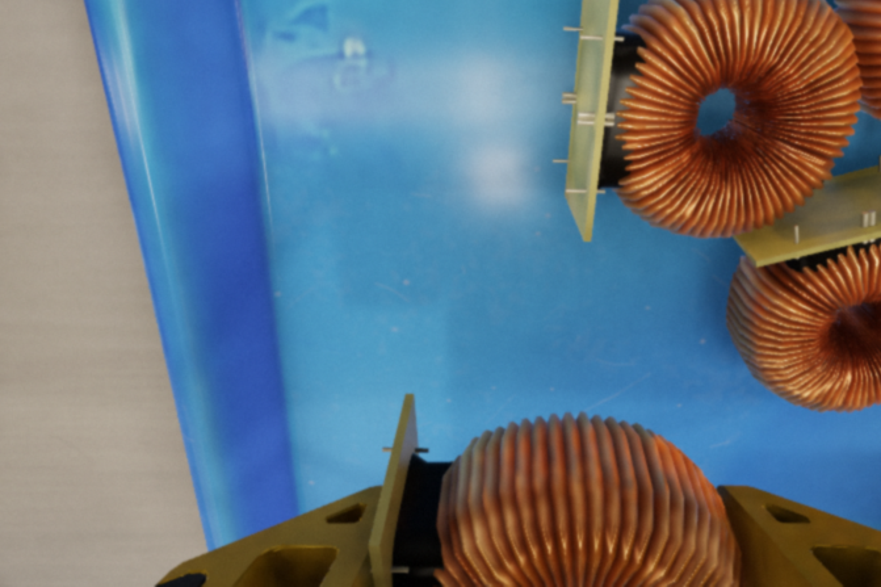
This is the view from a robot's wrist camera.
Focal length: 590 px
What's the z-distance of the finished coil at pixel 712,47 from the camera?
11.2 centimetres from the camera.
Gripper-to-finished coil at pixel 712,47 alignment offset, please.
Adjust 2.9 centimetres to the right and 7.5 centimetres up.
